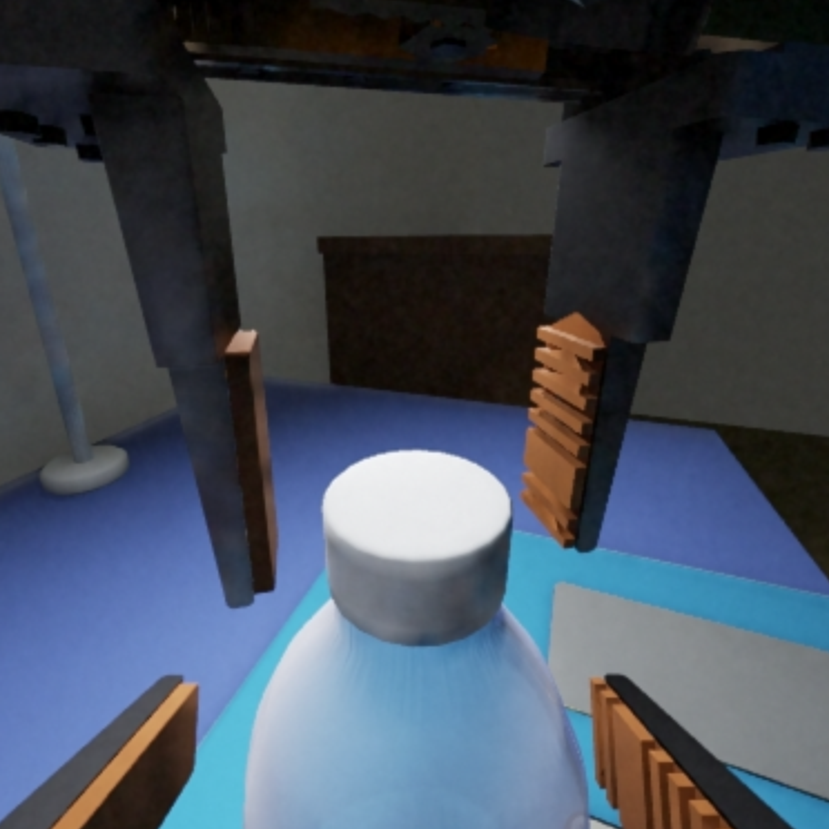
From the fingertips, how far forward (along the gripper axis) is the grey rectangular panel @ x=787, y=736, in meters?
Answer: about 0.113 meters
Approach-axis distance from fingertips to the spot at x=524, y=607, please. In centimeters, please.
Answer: about 17.7 centimeters
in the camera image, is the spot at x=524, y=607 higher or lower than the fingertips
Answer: higher
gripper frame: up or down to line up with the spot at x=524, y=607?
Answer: down
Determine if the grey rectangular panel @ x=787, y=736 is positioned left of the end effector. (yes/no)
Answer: no
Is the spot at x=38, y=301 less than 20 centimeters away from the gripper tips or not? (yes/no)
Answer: no
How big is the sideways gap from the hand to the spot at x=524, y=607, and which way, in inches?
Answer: right by 2.8 inches
